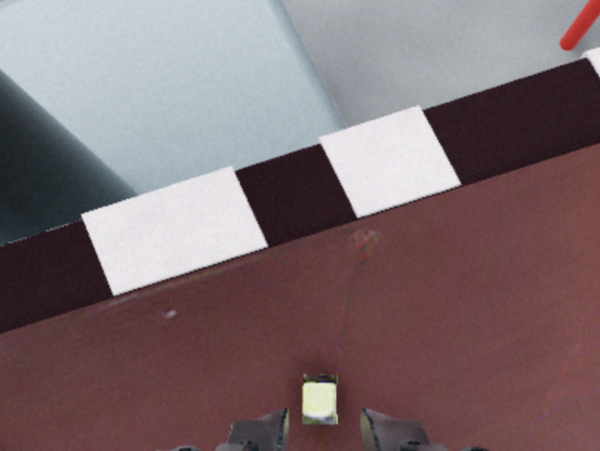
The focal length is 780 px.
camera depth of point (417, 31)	1076 millimetres
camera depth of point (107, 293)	284 millimetres
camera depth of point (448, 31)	1072 millimetres
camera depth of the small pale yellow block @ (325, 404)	254 millimetres
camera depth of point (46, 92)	822 millimetres
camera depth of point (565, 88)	285 millimetres
